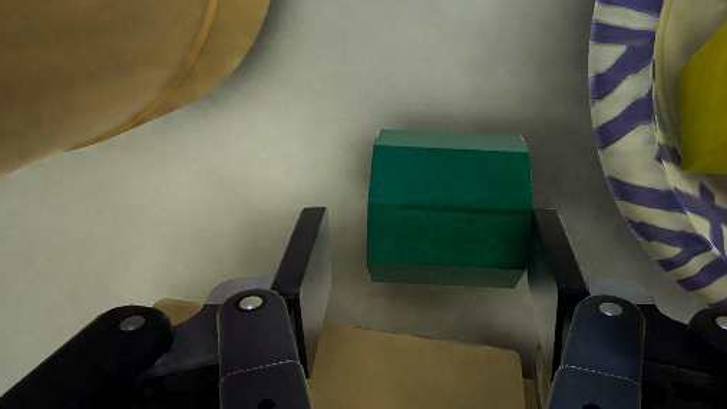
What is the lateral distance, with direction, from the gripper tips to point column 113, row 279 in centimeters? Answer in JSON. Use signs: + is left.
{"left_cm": 9.8}
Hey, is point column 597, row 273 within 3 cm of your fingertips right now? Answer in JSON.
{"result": false}
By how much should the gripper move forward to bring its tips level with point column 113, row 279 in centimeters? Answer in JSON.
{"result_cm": 2.9}
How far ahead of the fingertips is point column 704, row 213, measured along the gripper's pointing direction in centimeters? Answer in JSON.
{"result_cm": 0.7}
